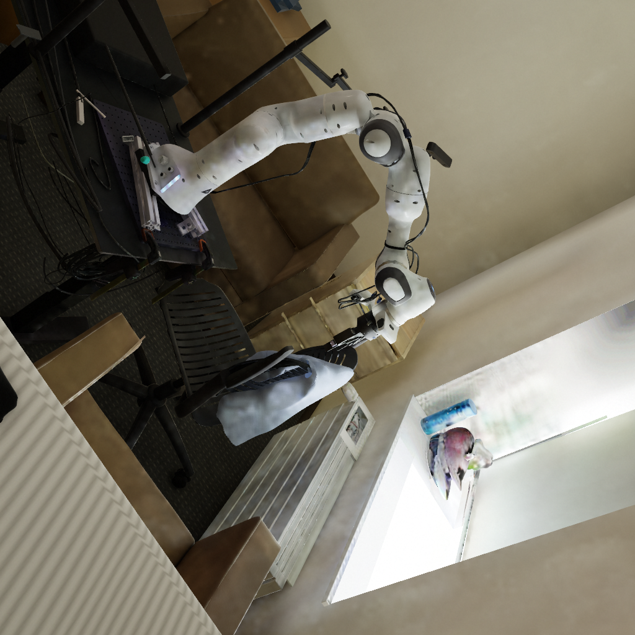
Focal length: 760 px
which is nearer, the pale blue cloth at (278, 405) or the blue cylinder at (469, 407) Weighing the pale blue cloth at (278, 405) against the blue cylinder at (469, 407) for camera distance, the nearer is the pale blue cloth.
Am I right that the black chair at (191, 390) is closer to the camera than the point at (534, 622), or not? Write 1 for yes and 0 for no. 0
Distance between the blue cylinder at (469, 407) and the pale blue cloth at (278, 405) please A straight line from the blue cylinder at (469, 407) to the pale blue cloth at (278, 405) would be 0.92m long.
